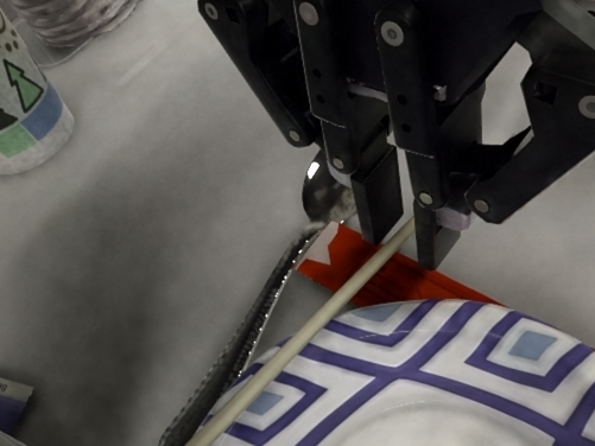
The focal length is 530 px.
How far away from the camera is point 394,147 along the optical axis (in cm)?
19.0

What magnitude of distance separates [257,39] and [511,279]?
0.439 ft

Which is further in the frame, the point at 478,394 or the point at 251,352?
the point at 251,352

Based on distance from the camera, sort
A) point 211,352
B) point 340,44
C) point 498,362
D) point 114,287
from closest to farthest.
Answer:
point 340,44 < point 498,362 < point 211,352 < point 114,287

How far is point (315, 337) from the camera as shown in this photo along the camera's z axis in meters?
0.18

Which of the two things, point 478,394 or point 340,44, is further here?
point 478,394

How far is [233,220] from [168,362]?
74 millimetres

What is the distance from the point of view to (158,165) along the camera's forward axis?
31.0 cm

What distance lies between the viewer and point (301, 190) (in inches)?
10.52

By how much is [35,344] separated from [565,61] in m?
0.25

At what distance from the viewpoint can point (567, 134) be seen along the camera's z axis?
110mm

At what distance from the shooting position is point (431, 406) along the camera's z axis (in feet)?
0.60

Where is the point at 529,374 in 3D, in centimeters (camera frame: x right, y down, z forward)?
(7.1, 4.6, 15.7)

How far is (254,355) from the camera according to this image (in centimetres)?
22.3

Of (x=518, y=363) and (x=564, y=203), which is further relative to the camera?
(x=564, y=203)

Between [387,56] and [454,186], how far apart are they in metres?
0.05

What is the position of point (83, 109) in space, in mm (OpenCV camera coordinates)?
(-141, -76, 364)

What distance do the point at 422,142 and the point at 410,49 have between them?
0.090 feet

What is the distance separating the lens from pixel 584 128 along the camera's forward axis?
10.6 cm

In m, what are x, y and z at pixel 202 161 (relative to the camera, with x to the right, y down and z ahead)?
(-0.052, -0.034, 0.301)

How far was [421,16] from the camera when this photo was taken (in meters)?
0.12

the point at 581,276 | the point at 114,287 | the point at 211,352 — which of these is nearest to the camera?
the point at 581,276

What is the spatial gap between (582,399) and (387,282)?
87 millimetres
